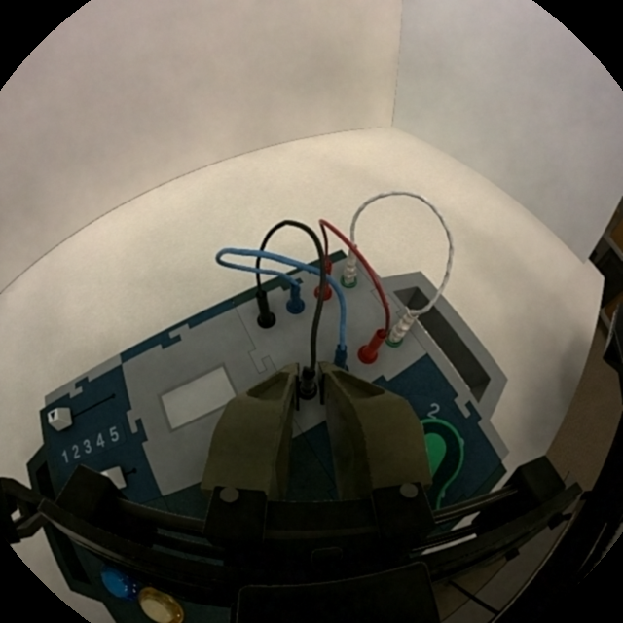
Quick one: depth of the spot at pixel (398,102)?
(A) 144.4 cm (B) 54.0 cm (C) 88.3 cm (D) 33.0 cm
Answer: B
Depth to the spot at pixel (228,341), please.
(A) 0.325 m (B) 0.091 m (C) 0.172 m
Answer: C
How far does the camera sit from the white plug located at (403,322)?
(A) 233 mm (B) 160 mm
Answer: B
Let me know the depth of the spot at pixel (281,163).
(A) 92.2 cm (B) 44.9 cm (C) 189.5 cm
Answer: B
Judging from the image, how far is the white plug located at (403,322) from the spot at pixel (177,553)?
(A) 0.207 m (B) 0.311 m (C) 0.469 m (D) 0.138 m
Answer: A
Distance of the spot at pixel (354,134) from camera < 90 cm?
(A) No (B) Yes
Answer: B
